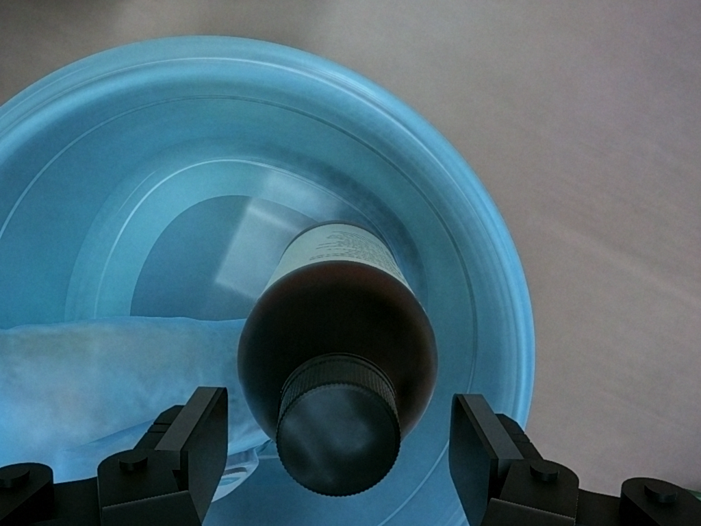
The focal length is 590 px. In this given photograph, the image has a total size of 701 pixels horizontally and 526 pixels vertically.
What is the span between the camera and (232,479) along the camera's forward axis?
0.257 meters

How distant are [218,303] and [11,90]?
0.507 ft

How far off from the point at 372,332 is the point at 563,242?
0.666ft

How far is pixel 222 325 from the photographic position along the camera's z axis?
25.7 centimetres

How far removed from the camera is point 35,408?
7.21 inches

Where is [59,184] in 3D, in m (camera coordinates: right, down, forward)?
(-0.131, -0.035, 0.264)

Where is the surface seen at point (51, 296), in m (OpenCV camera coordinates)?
(-0.154, 0.017, 0.301)

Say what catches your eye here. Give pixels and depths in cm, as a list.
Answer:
- dark bottle (351, 295): 17.0 cm

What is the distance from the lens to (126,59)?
213mm

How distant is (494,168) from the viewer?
0.320 meters

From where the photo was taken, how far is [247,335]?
0.587ft

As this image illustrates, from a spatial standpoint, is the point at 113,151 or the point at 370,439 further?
the point at 113,151

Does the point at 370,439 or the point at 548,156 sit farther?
the point at 548,156

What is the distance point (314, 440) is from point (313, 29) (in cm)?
23.3

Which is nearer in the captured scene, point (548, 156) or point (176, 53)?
point (176, 53)

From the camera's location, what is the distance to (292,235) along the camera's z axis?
321mm

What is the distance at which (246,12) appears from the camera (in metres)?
0.302

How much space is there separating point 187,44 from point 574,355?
264 mm
